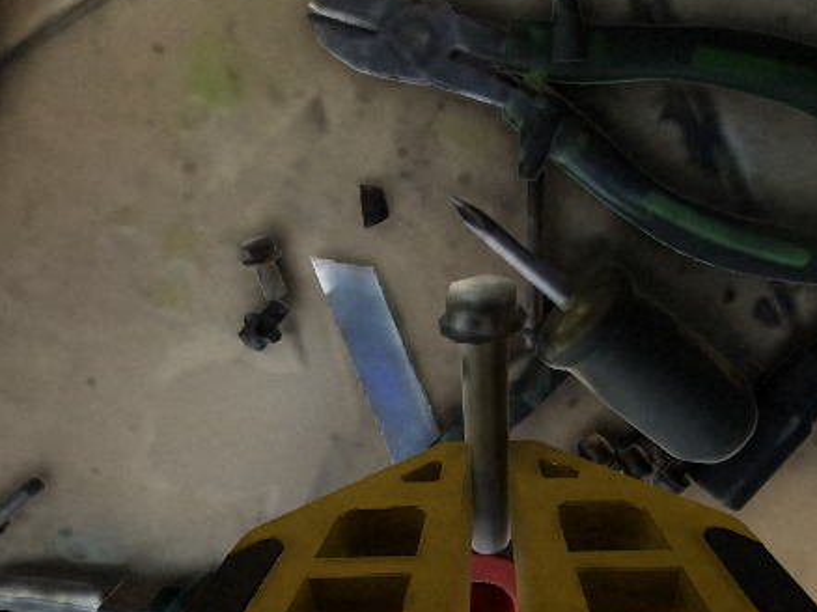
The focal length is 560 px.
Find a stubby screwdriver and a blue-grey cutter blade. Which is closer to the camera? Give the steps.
Stubby screwdriver: at (702, 405), depth ≈ 14.1 cm
Blue-grey cutter blade: at (357, 286), depth ≈ 16.4 cm
Compare the depths: 14.1 < 16.4
Answer: stubby screwdriver
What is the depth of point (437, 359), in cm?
17.2
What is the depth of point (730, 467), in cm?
15.9
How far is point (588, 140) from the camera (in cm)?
13.9
